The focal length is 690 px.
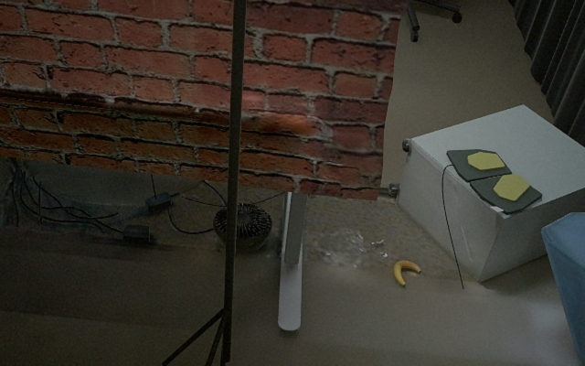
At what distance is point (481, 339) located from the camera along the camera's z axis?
2223 millimetres

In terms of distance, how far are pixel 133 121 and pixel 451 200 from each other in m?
1.223

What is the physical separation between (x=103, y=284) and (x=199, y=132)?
89.3cm

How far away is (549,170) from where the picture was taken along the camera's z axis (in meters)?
2.389

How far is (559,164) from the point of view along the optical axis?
2421 mm

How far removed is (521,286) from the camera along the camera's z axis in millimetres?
2405

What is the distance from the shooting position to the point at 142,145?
1.642 meters

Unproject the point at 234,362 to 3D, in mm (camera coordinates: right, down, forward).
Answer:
(-175, 542, 2078)

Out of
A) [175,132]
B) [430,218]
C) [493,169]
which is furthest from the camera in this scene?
[430,218]

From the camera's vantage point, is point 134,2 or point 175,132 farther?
point 175,132

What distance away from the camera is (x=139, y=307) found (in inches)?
86.56

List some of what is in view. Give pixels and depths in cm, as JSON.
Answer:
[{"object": "toy banana", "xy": [406, 263], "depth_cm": 240.6}]

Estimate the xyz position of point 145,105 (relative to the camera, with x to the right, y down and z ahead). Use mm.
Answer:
(-331, -174, 1552)

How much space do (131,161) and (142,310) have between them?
0.692 metres

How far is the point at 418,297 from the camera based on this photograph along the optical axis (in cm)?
232.8

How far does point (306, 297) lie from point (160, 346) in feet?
1.645

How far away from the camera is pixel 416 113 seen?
3136 mm

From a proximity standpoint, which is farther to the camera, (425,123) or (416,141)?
(425,123)
